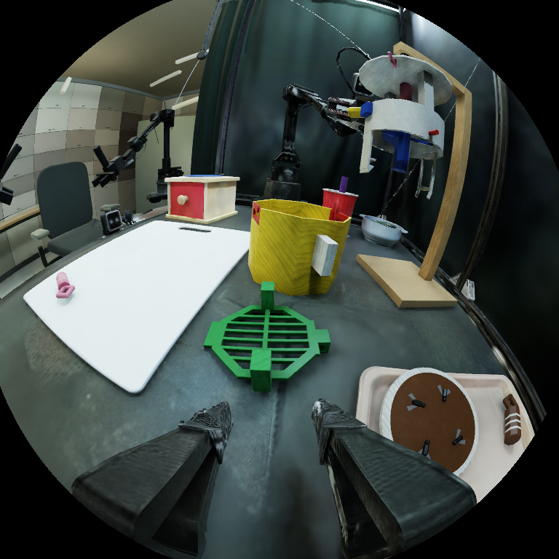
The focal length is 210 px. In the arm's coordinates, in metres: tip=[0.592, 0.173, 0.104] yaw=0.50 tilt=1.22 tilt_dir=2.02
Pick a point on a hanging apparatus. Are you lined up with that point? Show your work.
Hanging apparatus: pixel (405, 88)
Where the gripper would land, going straight down: (266, 429)
Offset right in the picture ~ 0.137 m
Offset up in the picture ~ 0.207 m
Picture right, in the arm's axes = (cos(yaw), sin(yaw)) = (cos(0.50), sin(0.50)) = (0.878, 0.479)
Picture up, in the arm's axes = (-sin(yaw), cos(yaw)) = (-0.479, 0.878)
Move = offset right * picture right + offset up * picture up = 0.137 * (0.878, 0.479) + 0.207 * (-0.479, 0.878) = (0.021, 0.247) m
Target = tip + move = (0.592, 0.173) + (0.021, 0.247) = (0.613, 0.420) m
Distance to move = sqrt(0.021**2 + 0.247**2) = 0.248 m
Lined up (within 0.02 m)? 0.248 >= 0.02, so no
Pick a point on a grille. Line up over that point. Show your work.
Grille: pixel (258, 373)
Where the gripper would land, going straight down: (266, 429)
Offset right in the picture ~ -0.008 m
Offset up in the picture ~ 0.025 m
Picture right, in the arm's axes = (cos(yaw), sin(yaw)) = (cos(0.50), sin(0.50)) = (0.878, 0.479)
Picture up, in the arm's axes = (-sin(yaw), cos(yaw)) = (-0.479, 0.878)
Move = offset right * picture right + offset up * picture up = -0.008 * (0.878, 0.479) + 0.025 * (-0.479, 0.878) = (-0.019, 0.018) m
Target = tip + move = (0.592, 0.173) + (-0.019, 0.018) = (0.573, 0.191) m
Distance to move = sqrt((-0.019)**2 + 0.018**2) = 0.026 m
Already lined up (within 0.02 m)? 0.026 >= 0.02, so no
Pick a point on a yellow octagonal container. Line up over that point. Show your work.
Yellow octagonal container: pixel (293, 260)
Where the gripper would land, going straight down: (266, 429)
Offset right in the picture ~ 0.018 m
Offset up in the picture ~ 0.153 m
Picture right, in the arm's axes = (cos(yaw), sin(yaw)) = (cos(0.50), sin(0.50)) = (0.878, 0.479)
Picture up, in the arm's axes = (-sin(yaw), cos(yaw)) = (-0.479, 0.878)
Move = offset right * picture right + offset up * picture up = 0.018 * (0.878, 0.479) + 0.153 * (-0.479, 0.878) = (-0.057, 0.143) m
Target = tip + move = (0.592, 0.173) + (-0.057, 0.143) = (0.535, 0.316) m
Distance to move = sqrt((-0.057)**2 + 0.143**2) = 0.154 m
Already lined up (within 0.02 m)? 0.154 >= 0.02, so no
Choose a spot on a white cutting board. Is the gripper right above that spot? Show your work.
White cutting board: pixel (164, 268)
Where the gripper would land, going straight down: (266, 429)
Offset right in the picture ~ -0.147 m
Offset up in the picture ~ 0.176 m
Picture right, in the arm's axes = (cos(yaw), sin(yaw)) = (cos(0.50), sin(0.50)) = (0.878, 0.479)
Picture up, in the arm's axes = (-sin(yaw), cos(yaw)) = (-0.479, 0.878)
Move = offset right * picture right + offset up * picture up = -0.147 * (0.878, 0.479) + 0.176 * (-0.479, 0.878) = (-0.213, 0.084) m
Target = tip + move = (0.592, 0.173) + (-0.213, 0.084) = (0.379, 0.257) m
Distance to move = sqrt((-0.213)**2 + 0.084**2) = 0.229 m
Lined up (within 0.02 m)? 0.229 >= 0.02, so no
